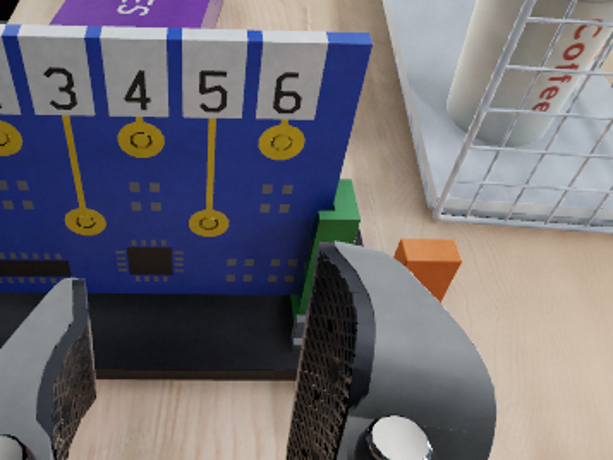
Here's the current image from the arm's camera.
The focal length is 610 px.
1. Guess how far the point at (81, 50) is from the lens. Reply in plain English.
Approximately 188 millimeters.
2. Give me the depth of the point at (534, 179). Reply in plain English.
Close to 411 millimeters.
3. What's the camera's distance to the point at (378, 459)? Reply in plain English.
I'd say 77 millimeters.
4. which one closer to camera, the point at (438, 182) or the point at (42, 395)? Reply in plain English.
Pretty sure it's the point at (42, 395).
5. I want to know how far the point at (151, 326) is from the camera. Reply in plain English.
Depth: 301 millimeters.
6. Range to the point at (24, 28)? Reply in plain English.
184 millimeters, roughly.
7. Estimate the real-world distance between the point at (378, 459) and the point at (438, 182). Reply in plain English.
Roughly 333 millimeters in a straight line.
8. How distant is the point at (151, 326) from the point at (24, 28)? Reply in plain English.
Roughly 164 millimeters in a straight line.
